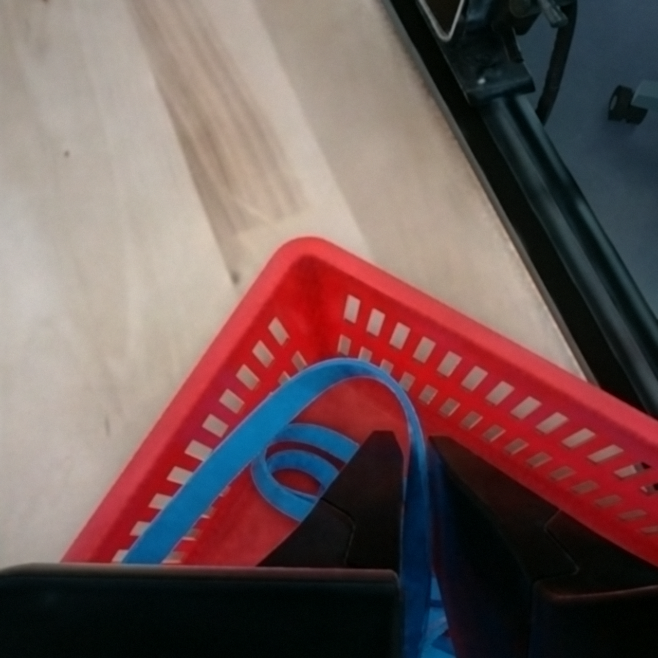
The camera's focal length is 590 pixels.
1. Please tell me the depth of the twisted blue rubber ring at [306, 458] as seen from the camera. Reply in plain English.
About 16.7cm from the camera.
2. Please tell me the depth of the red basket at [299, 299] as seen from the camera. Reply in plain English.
About 15.0cm from the camera.
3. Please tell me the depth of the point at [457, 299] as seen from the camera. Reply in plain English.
About 19.3cm from the camera.
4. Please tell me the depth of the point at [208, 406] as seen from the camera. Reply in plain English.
About 13.4cm from the camera.
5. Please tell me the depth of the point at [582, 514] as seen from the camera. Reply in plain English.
About 17.1cm from the camera.
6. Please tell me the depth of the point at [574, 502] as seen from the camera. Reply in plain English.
About 17.0cm from the camera.
